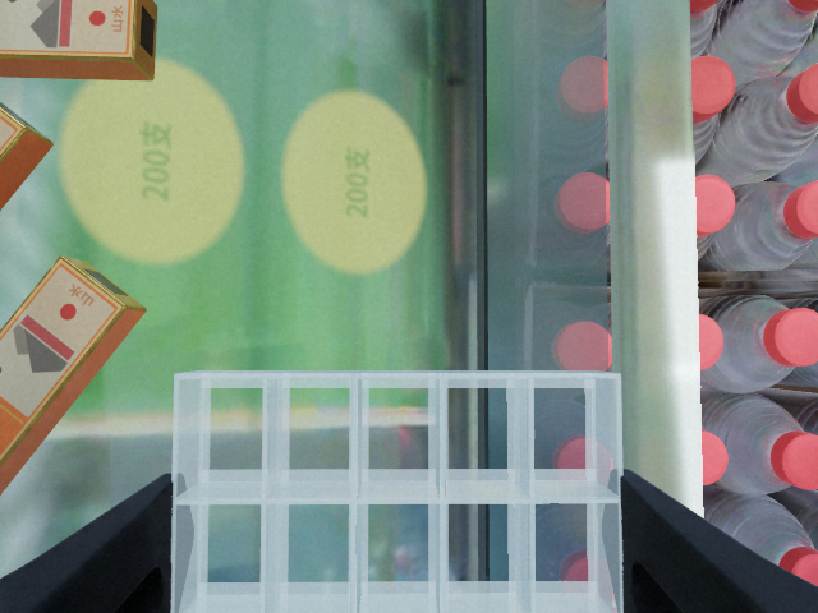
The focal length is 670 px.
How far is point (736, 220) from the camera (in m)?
0.406
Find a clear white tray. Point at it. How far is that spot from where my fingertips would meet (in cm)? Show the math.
Where the fingertips would meet: at (398, 499), depth ≈ 11.3 cm
Clear white tray: at (192, 401), depth ≈ 11.2 cm
Forward = object depth - fingertip depth = 11.2 - 11.3 = -0.1 cm
Right of the fingertips ≈ -3.4 cm
Down from the fingertips ≈ -1.7 cm
Straight-line distance = sqrt(forward^2 + right^2 + down^2) = sqrt((-0.1)^2 + (-3.4)^2 + (-1.7)^2) = 3.8 cm
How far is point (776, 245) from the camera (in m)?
0.392
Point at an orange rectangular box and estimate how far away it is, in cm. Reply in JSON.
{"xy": [65, 308], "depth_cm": 13.5}
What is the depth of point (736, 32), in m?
0.420
